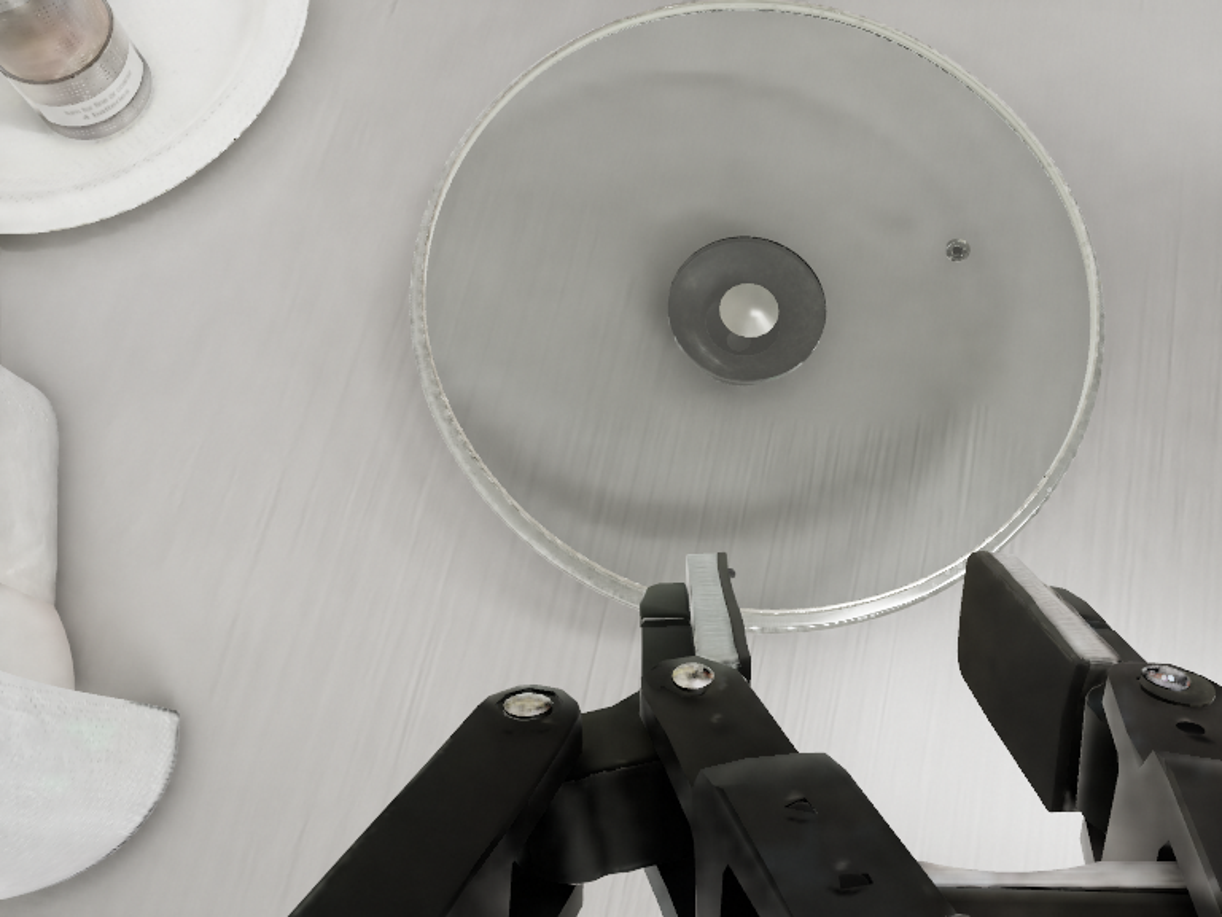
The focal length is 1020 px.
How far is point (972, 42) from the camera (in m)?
0.449
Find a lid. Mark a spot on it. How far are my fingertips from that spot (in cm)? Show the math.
Where the fingertips would meet: pixel (841, 601), depth ≈ 16.2 cm
Lid: pixel (634, 228), depth ≈ 38.7 cm
Ahead = object depth - fingertip depth = 38.7 - 16.2 = 22.5 cm
Right of the fingertips ≈ -2.8 cm
Down from the fingertips ≈ -11.0 cm
Total distance = √(ahead² + right² + down²) = √(22.5² + (-2.8)² + (-11.0)²) = 25.2 cm
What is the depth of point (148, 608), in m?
0.378
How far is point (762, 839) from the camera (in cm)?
8.2
